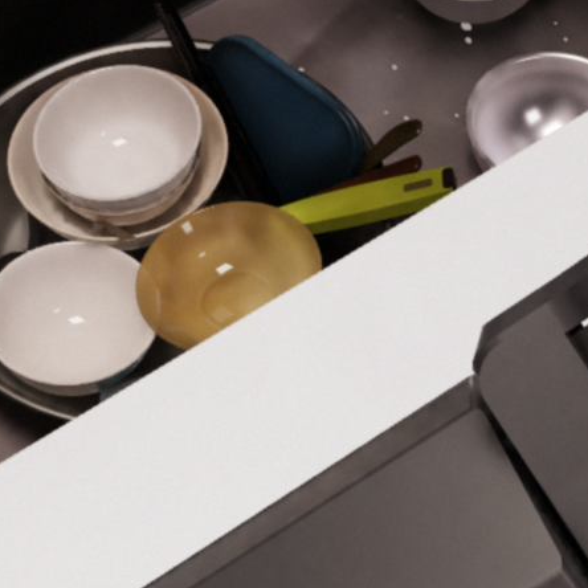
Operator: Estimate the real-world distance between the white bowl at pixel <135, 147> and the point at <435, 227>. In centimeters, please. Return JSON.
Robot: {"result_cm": 31.0}
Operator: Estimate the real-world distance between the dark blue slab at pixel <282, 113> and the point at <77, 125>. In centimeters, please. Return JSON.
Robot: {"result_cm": 14.6}
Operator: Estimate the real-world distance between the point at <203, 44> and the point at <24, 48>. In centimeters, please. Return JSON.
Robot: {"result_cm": 13.8}
